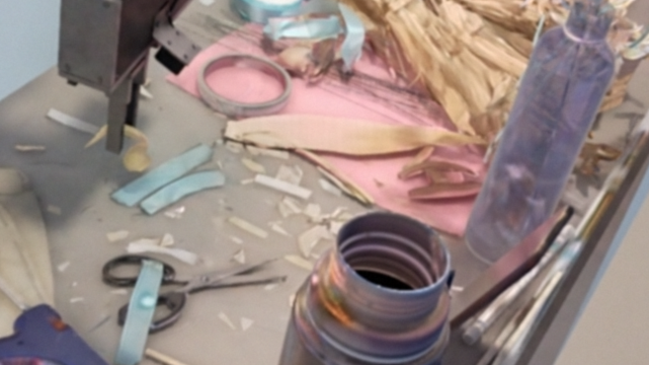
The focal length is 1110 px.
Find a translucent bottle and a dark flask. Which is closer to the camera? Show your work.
Translucent bottle: pixel (539, 169), depth ≈ 86.6 cm
Dark flask: pixel (388, 291), depth ≈ 53.5 cm
Comparison: 53.5 < 86.6
Closer: dark flask
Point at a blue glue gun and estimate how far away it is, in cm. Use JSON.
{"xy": [36, 343], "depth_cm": 76.8}
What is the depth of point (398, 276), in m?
0.612
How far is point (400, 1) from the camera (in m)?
1.108
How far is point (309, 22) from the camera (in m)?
1.100
